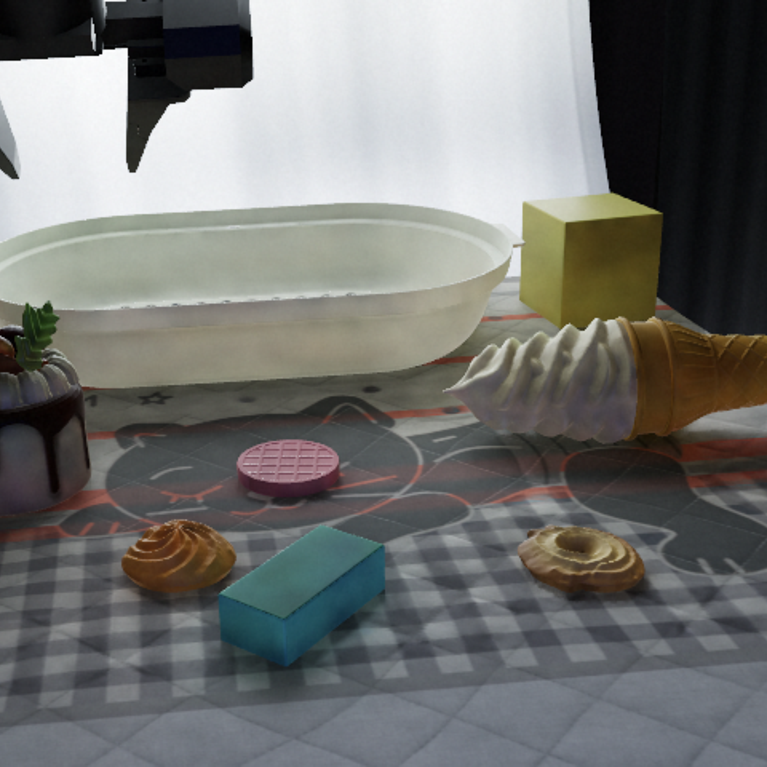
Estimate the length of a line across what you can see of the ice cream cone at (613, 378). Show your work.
Physical size ≈ 5.4 cm
Edge pixels: (612, 319), (615, 442)
Apparent size = √((615 − 612)² + (442 − 319)²) = 123 px
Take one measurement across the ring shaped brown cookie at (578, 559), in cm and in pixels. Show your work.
Physical size ≈ 4.2 cm
Edge pixels: (520, 559), (641, 559)
Apparent size = 641 − 520 = 121 px
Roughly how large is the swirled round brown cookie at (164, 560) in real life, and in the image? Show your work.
Physical size ≈ 4.0 cm
Edge pixels: (124, 573), (227, 541)
Apparent size = √((227 − 124)² + (573 − 541)²) = 108 px
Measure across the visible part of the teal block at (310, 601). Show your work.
Physical size ≈ 3.3 cm
Edge pixels: (274, 556), (332, 629)
Apparent size = √((332 − 274)² + (629 − 556)²) = 93 px
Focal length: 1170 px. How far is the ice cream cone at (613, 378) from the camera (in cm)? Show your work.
Distance from the camera = focal length × physical size ÷ apparent size = 1170 × 5.4 ÷ 123 = 51.4 cm
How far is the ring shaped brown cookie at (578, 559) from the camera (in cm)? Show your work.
Distance from the camera = focal length × physical size ÷ apparent size = 1170 × 4.2 ÷ 121 = 40.6 cm
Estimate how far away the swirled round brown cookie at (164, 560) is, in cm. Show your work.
Distance from the camera = focal length × physical size ÷ apparent size = 1170 × 4.0 ÷ 108 = 43.3 cm
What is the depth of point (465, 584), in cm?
41.8
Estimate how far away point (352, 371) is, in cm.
60.8
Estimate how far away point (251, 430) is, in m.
0.558
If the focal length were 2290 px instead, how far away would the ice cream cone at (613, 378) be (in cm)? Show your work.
Distance from the camera = focal length × physical size ÷ apparent size = 2290 × 5.4 ÷ 123 = 100.5 cm
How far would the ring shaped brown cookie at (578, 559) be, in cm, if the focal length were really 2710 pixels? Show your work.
Distance from the camera = focal length × physical size ÷ apparent size = 2710 × 4.2 ÷ 121 = 94.1 cm
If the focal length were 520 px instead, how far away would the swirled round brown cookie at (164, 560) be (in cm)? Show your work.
Distance from the camera = focal length × physical size ÷ apparent size = 520 × 4.0 ÷ 108 = 19.3 cm
